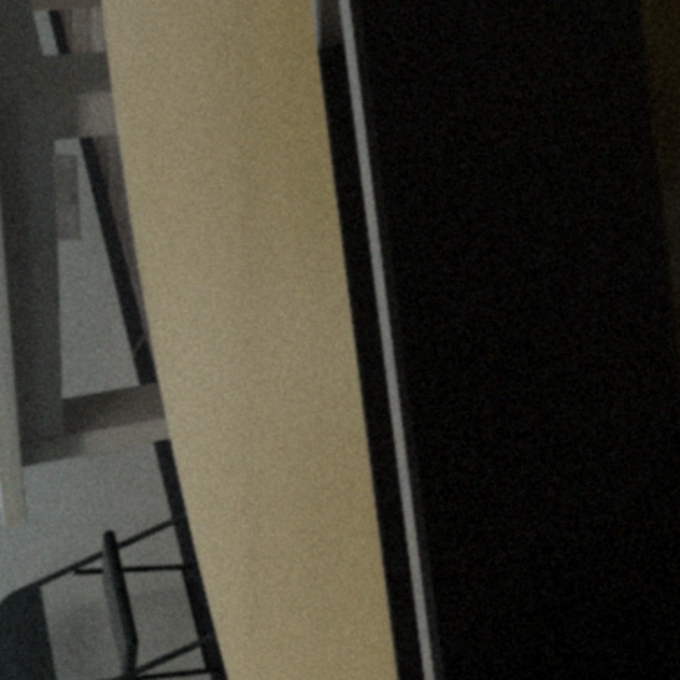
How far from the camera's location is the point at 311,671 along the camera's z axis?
351 mm

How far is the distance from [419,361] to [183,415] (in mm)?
431

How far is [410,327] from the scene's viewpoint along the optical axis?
0.062 meters

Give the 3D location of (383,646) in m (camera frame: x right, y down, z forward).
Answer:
(0.010, 0.069, 0.281)

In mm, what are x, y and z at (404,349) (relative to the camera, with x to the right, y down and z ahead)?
(3, 0, 62)

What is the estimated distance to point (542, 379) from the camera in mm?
63

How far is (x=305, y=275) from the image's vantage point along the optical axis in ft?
0.963

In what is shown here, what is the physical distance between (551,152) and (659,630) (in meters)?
0.026

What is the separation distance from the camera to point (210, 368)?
422 millimetres

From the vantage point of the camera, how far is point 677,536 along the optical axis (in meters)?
0.064

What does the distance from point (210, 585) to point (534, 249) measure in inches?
17.38

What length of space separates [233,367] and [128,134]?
6.42 inches

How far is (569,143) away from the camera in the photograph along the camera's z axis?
0.201ft

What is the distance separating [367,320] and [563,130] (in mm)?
141

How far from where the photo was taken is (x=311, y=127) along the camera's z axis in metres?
0.271

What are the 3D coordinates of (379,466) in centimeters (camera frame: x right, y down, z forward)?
(0.7, 2.1, 20.4)

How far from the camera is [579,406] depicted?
0.206 feet
